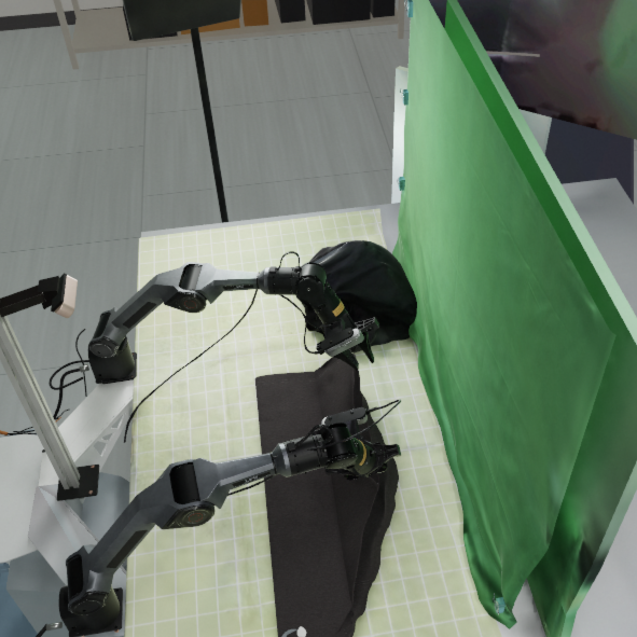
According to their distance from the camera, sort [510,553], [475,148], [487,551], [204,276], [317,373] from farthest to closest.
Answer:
[317,373] → [204,276] → [487,551] → [510,553] → [475,148]

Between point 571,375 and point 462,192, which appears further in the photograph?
point 462,192

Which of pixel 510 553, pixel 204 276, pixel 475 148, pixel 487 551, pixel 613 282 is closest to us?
pixel 613 282

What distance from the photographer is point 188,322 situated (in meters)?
2.04

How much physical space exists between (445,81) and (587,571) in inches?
33.53

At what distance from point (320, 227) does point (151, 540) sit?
1.00 meters

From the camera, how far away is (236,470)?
133.1 cm

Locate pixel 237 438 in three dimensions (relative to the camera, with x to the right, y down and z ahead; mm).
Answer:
(-178, 263, 1794)

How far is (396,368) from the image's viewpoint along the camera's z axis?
6.262 ft

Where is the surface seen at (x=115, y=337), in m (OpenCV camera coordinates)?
(-0.448, 0.042, 1.803)

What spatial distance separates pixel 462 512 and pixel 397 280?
1.902 feet

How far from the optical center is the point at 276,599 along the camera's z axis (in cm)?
153.5

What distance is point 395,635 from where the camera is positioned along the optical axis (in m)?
1.49

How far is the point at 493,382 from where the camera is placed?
1.40 m

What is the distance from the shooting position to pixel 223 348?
6.463 feet

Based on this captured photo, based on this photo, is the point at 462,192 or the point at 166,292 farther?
the point at 166,292

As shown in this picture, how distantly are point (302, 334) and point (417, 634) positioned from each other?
0.77 meters

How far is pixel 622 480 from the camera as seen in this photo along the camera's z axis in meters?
1.04

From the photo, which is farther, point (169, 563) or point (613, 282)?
point (169, 563)

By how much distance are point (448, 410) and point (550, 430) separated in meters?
0.60

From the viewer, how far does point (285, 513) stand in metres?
1.65

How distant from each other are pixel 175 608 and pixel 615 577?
838 millimetres

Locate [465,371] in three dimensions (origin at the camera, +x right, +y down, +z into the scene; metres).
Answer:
(0.292, 0.105, 1.596)
